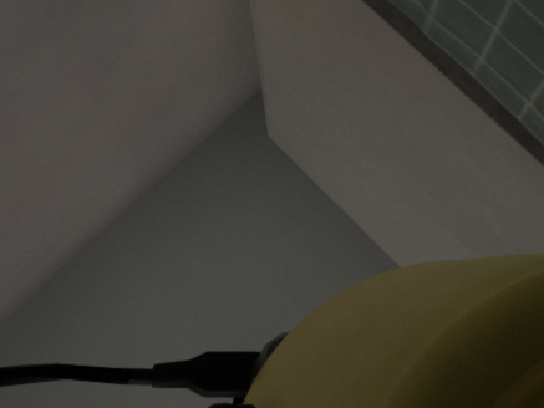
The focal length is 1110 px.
**Which of the spot at pixel (342,388) and the spot at pixel (342,100) is at the greater distance from the camera?**
The spot at pixel (342,100)

**Could you figure out which of the spot at pixel (19,289) and the spot at pixel (511,274) is farther away?**
The spot at pixel (19,289)

**Work out how far the spot at pixel (238,52) is from the camera's viewpoint. Roughly is fine. Say it as you would aloud.**
One hundred eighteen centimetres

**What distance is the spot at pixel (351,25) from the camera at? Roughly is fine. Say it as you would aloud.**
Eighty-three centimetres

